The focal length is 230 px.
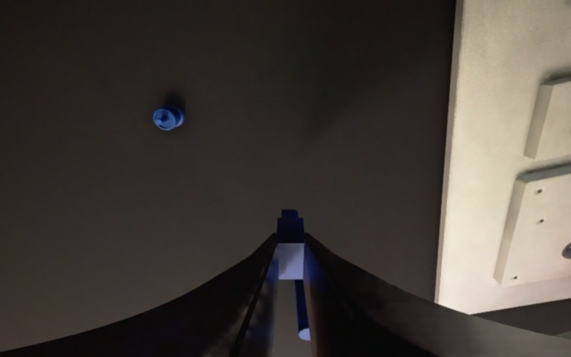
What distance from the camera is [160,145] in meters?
0.160

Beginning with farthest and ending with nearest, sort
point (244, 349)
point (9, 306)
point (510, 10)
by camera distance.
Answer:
point (9, 306) → point (510, 10) → point (244, 349)

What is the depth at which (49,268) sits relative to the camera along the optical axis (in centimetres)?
20.5

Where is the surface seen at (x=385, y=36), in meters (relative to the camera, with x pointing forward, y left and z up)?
(0.137, -0.059, 0.083)

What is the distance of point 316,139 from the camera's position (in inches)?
6.37

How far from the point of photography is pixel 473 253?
0.203 metres

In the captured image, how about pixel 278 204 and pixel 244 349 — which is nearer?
pixel 244 349

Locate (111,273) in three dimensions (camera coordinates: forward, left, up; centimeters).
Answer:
(20.9, 15.7, -8.6)

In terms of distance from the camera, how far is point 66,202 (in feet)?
0.581

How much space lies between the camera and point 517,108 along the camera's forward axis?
15.0 centimetres

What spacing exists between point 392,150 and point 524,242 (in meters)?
0.137

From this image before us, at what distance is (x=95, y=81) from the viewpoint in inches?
5.59

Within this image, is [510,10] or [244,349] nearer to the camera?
[244,349]

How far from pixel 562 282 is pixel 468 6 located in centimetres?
27.3

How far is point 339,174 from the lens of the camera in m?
0.174

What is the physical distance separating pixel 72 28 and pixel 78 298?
0.764ft

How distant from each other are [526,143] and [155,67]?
249mm
